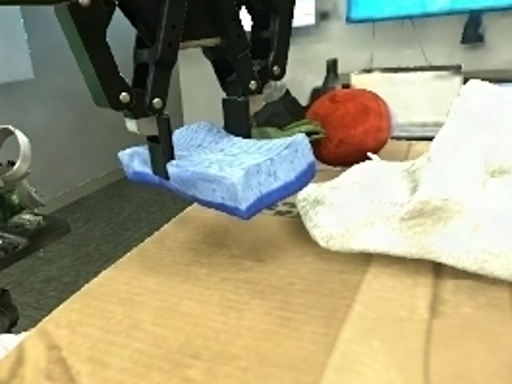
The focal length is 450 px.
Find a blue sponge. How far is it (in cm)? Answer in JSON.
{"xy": [219, 170], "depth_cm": 22.4}
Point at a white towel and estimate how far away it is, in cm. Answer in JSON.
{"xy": [491, 215], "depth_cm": 22.2}
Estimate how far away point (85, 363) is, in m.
0.199
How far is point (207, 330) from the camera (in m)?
0.214
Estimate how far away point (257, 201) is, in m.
0.223
